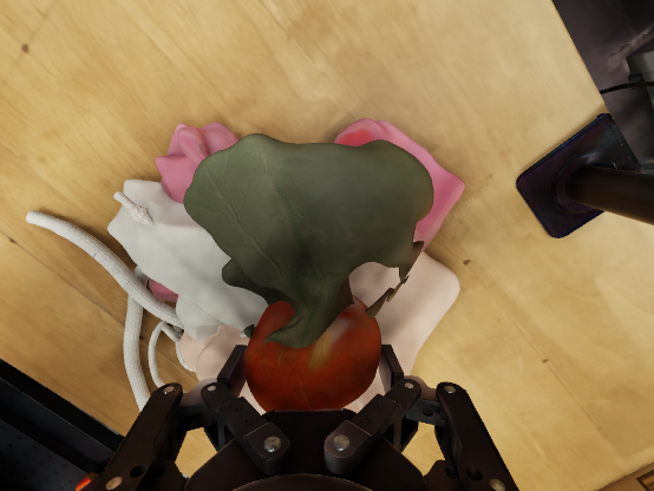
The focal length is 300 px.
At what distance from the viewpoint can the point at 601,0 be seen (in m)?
0.929

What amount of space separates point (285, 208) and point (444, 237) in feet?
0.581

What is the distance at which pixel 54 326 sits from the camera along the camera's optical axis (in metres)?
0.311

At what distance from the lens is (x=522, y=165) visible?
249 millimetres

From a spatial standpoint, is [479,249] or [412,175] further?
[479,249]

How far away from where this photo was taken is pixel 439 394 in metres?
0.144

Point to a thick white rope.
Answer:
(73, 231)

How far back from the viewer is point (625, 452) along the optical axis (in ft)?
1.216

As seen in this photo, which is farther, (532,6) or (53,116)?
(53,116)

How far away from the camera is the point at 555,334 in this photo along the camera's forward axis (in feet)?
1.012

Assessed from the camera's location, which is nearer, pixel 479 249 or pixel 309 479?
pixel 309 479

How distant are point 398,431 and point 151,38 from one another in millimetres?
294

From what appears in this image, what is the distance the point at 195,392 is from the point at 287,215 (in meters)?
0.102

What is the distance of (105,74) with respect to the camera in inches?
8.93

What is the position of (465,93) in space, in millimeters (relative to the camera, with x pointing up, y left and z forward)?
(114, -105, 230)

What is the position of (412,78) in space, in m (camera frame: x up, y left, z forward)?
(0.124, -0.064, 0.226)

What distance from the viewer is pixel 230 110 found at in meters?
0.235

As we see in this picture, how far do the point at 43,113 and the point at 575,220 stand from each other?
1.450 feet
